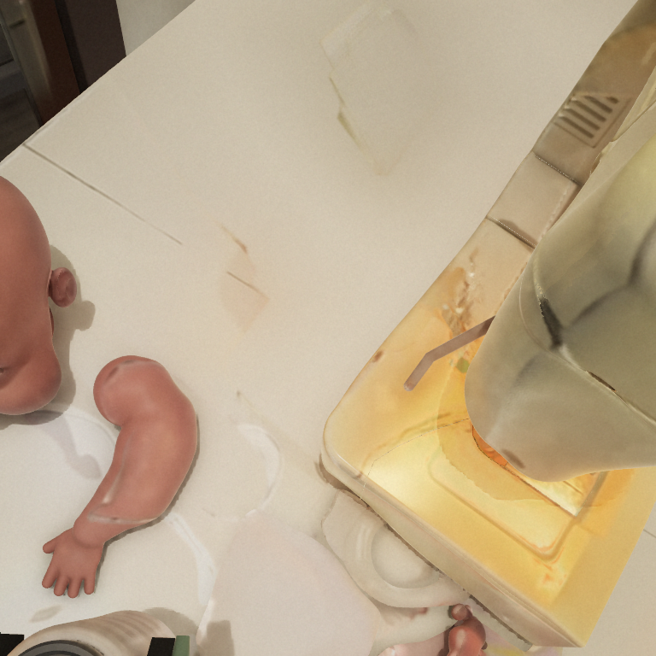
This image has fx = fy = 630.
The surface at (496, 528) sits 33.4 centimetres from the camera.
The surface at (562, 120) sits 40.8 centimetres from the camera.
Along the camera's viewing axis, the surface at (465, 489) is 34.0 centimetres out.
In camera coordinates, the surface at (628, 525) has a depth of 34.5 centimetres.
The depth of the surface at (630, 115) is 25.1 centimetres.
The actual distance between the surface at (348, 421) and the surface at (562, 120) is close to 24.1 centimetres.
